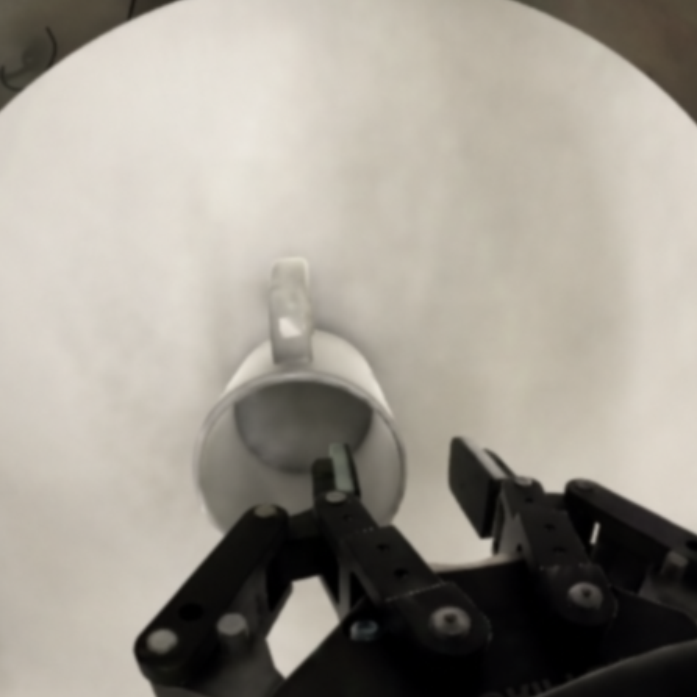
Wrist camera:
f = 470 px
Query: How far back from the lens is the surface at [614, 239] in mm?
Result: About 262 millimeters
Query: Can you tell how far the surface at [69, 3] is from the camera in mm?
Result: About 790 millimeters
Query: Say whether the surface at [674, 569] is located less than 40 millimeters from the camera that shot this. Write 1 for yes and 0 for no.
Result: 0
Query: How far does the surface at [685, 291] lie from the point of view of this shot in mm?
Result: About 274 millimeters
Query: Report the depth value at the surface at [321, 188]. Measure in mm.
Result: About 241 millimeters
